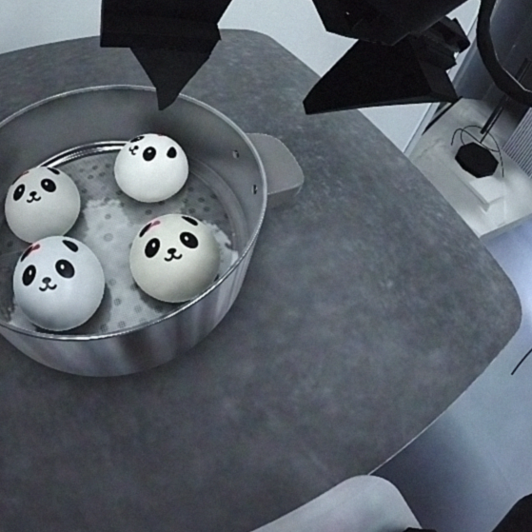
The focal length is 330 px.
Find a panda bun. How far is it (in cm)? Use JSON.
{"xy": [179, 245], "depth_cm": 22.0}
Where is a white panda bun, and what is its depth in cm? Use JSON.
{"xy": [146, 174], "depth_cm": 26.5}
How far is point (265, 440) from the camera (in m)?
0.192
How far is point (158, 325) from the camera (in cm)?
15.2
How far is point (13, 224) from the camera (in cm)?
21.2
